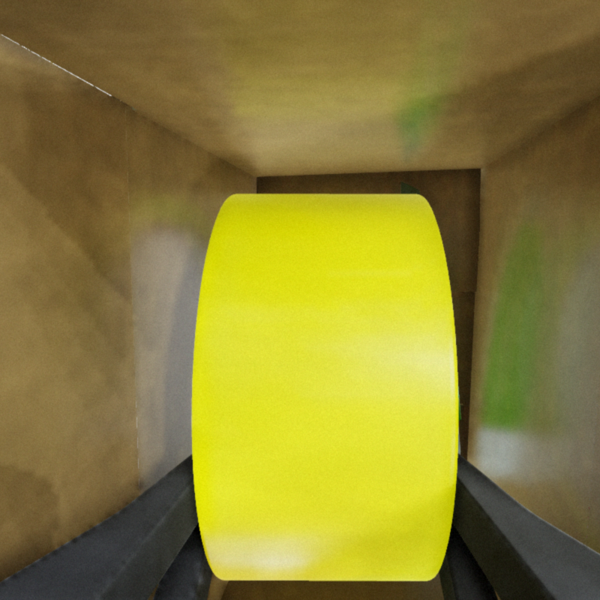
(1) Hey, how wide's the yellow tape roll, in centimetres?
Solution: About 4.6 cm across.
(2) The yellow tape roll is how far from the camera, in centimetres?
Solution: The camera is 8.5 cm from the yellow tape roll.
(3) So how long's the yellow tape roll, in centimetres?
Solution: around 7.9 cm
